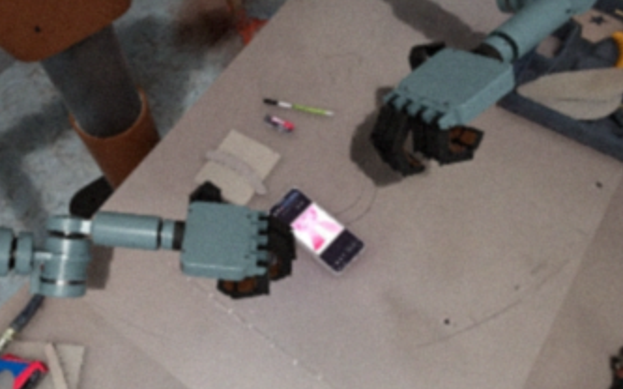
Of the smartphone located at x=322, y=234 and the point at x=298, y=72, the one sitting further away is the point at x=298, y=72.
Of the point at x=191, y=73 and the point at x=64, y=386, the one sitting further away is the point at x=191, y=73.
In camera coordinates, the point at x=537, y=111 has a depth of thirty-six inches.
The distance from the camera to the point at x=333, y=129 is thirty-six inches.
